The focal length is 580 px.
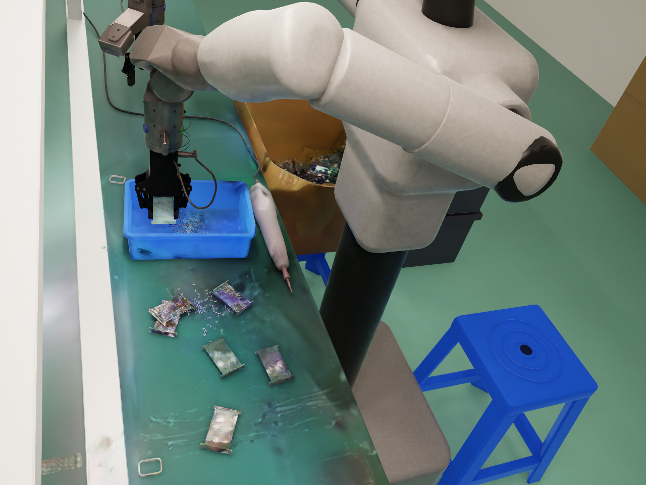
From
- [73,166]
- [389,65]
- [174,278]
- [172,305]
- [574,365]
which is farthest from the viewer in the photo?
[574,365]

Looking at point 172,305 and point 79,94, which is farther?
point 79,94

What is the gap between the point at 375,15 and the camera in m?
0.813

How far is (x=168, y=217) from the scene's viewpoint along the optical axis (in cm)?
98.5

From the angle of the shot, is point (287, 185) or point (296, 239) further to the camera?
point (296, 239)

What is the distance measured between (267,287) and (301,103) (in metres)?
0.810

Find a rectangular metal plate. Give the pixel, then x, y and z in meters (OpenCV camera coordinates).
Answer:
(232, 367), at (-0.140, 0.193, 0.890)

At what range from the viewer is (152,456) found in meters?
0.773

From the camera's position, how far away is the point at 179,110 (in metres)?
0.841

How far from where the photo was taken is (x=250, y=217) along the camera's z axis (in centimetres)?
106.3

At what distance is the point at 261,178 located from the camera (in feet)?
4.172

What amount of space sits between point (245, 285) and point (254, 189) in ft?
0.766

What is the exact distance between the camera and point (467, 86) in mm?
715

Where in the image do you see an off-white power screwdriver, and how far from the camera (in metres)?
(278, 255), 1.065 metres

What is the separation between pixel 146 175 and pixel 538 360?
1044 mm

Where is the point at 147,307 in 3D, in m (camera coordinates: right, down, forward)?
(-0.290, 0.108, 0.952)

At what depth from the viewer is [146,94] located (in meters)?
0.836

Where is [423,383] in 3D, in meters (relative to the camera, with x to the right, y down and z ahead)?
(0.302, 0.422, 1.726)

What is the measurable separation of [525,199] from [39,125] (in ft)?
1.726
